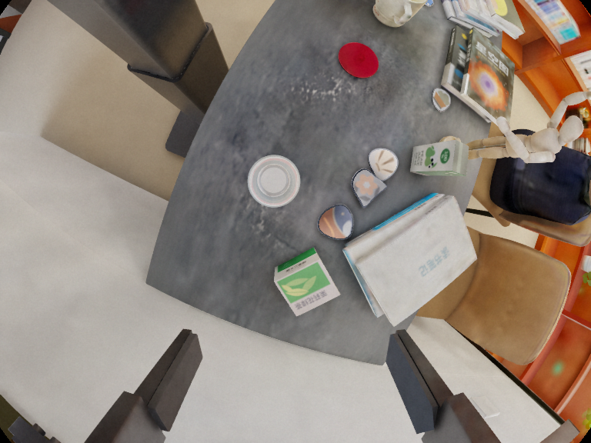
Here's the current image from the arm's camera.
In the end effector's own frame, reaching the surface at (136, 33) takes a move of 0.227 metres left, 0.289 metres up and 0.199 metres forward.
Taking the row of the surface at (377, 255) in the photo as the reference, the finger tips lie below it.
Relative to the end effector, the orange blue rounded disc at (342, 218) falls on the right.
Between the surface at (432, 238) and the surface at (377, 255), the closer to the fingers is the surface at (377, 255).
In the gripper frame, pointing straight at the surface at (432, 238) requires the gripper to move down.
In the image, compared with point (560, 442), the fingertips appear higher.
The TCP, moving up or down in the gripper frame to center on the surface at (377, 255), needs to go 0.064 metres down.
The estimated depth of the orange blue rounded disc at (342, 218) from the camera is 0.457 metres.
